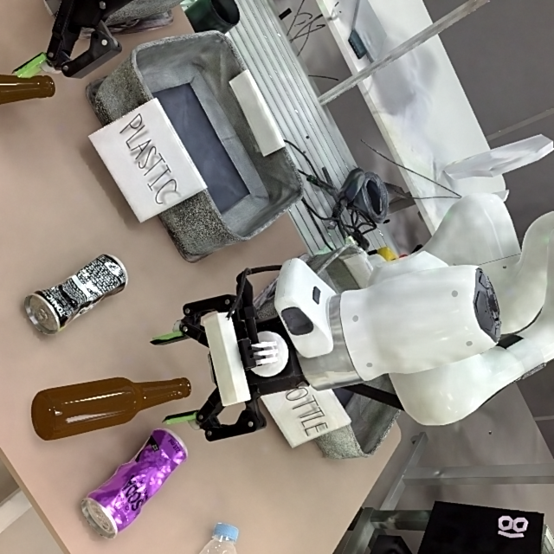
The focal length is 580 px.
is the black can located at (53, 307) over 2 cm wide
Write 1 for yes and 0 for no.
1
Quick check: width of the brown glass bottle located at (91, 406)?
Somewhere near 5.2 cm.
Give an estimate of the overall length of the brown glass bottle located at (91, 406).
It comes to about 19.0 cm.
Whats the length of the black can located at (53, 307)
Maybe 11.9 cm.
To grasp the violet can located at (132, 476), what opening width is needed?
5.0 cm, roughly.
